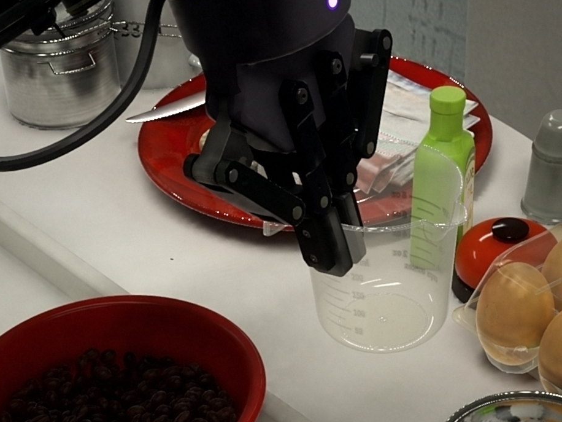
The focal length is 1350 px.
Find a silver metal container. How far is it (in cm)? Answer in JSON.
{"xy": [91, 82], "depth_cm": 104.5}
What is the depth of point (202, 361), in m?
0.755
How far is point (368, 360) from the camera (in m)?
0.805
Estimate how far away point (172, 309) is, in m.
0.760
